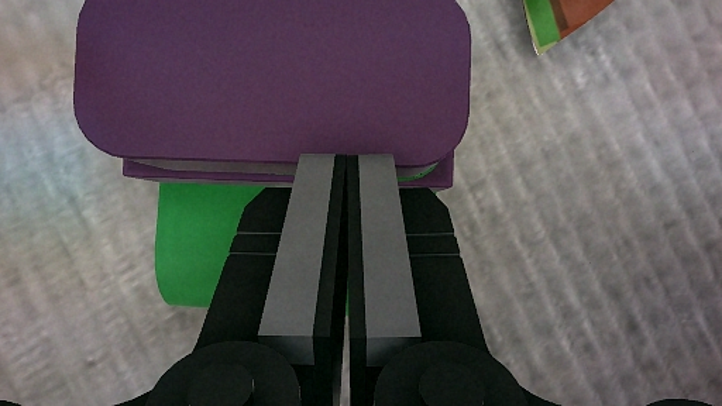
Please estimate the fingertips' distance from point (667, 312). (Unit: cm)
12.4 cm

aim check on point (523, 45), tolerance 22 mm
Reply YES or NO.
NO

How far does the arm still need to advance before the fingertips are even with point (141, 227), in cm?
6.3 cm

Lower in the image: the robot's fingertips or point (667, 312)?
point (667, 312)

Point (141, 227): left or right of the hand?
left

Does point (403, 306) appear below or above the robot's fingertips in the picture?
below

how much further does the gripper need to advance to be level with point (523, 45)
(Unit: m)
0.096 m

